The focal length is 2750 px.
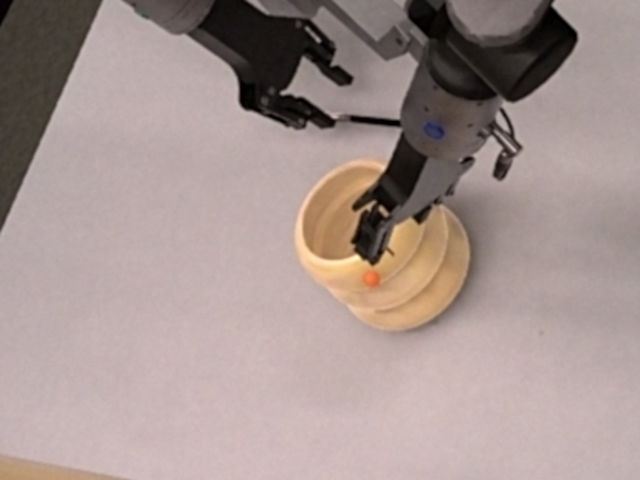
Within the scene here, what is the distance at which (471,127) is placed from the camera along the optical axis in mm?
1680

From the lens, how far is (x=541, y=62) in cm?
159.9

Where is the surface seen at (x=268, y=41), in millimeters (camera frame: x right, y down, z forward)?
(-39, -152, 2103)

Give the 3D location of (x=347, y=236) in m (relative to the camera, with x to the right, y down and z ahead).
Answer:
(0.021, -0.003, 2.069)

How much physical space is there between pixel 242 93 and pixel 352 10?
410 millimetres

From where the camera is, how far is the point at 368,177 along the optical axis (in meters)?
2.039

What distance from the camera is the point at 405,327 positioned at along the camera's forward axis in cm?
202.9

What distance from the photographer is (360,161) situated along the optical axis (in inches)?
79.22

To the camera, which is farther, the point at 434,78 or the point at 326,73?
the point at 326,73

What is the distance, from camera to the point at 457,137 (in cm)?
168.8

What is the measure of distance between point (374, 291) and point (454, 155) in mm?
302

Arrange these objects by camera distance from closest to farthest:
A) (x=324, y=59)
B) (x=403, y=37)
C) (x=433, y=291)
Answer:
(x=403, y=37)
(x=433, y=291)
(x=324, y=59)

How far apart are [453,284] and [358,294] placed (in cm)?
7.2

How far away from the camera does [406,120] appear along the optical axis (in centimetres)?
170.7

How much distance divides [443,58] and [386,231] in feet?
0.598

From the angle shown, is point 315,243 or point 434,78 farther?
point 315,243

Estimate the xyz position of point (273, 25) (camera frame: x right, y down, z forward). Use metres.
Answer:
(-0.036, -0.164, 2.107)

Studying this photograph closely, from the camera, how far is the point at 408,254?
1974mm

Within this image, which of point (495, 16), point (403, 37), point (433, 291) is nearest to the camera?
point (495, 16)

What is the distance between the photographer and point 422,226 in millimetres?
1980

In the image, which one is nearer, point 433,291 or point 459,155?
point 459,155

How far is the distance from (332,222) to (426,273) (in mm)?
101

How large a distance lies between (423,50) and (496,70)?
7.4 cm
